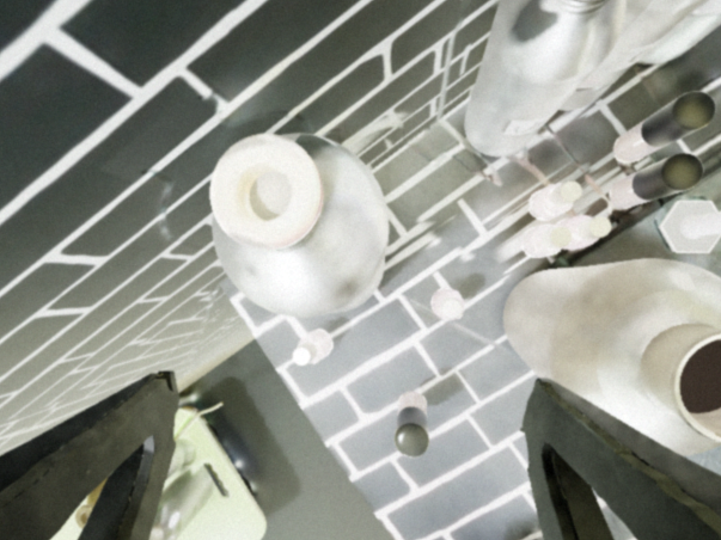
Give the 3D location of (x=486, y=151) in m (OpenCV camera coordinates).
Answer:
(0.105, -0.101, 0.381)

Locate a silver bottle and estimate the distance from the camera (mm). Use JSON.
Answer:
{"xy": [551, 55], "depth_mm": 221}

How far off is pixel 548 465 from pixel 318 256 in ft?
0.39

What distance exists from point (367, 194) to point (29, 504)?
0.16m

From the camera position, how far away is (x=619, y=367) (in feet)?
0.60

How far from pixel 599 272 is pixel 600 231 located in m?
0.13

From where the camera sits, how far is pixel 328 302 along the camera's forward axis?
20.6 centimetres

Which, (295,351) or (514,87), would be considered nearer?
(514,87)

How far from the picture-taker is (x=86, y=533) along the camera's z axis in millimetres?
78

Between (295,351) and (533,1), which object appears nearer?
(533,1)

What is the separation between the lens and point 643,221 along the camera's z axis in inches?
14.80

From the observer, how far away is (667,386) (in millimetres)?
158

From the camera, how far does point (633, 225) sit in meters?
0.38

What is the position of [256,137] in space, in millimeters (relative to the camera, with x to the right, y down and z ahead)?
(-38, -46, 153)

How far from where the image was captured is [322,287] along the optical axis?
194 millimetres

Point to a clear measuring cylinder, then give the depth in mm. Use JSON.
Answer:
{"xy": [689, 218], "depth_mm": 364}

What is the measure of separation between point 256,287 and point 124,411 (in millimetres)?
123

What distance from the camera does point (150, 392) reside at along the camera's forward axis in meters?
0.09

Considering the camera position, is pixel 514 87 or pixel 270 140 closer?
pixel 270 140
